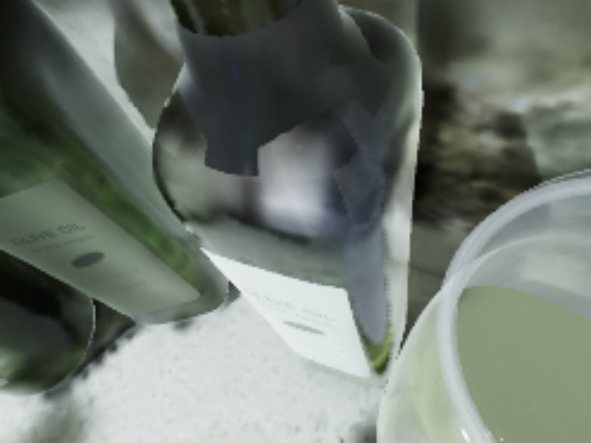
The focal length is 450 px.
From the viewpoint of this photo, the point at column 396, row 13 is 5.1 in away.
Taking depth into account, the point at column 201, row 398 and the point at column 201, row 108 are 9.2 in apart.
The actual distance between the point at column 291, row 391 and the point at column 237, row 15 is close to 9.4 in.
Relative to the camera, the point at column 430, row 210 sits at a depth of 8.5 in.
